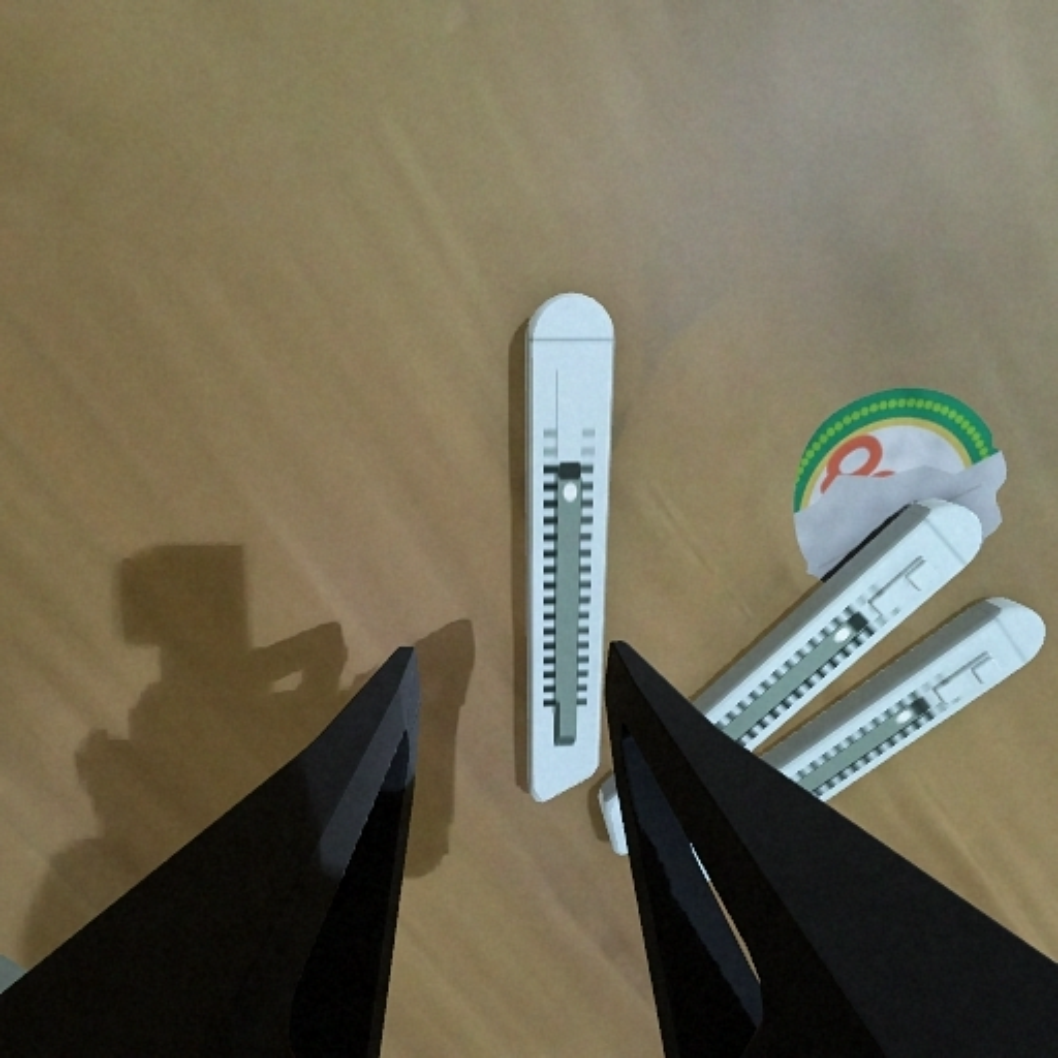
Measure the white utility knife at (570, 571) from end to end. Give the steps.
Real span ~ 14.7 cm
Endpoints: (570, 293), (570, 787)
Span in the image = 787 - 293 = 494 px
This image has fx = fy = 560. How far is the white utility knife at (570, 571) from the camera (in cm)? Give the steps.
Distance from the camera = focal length * real span / span in the image = 560 * 14.7 / 494 = 16.7 cm
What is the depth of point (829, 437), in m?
0.164
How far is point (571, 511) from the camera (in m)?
0.155
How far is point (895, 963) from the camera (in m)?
0.041
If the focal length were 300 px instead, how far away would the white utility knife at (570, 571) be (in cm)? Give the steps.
Distance from the camera = focal length * real span / span in the image = 300 * 14.7 / 494 = 8.9 cm
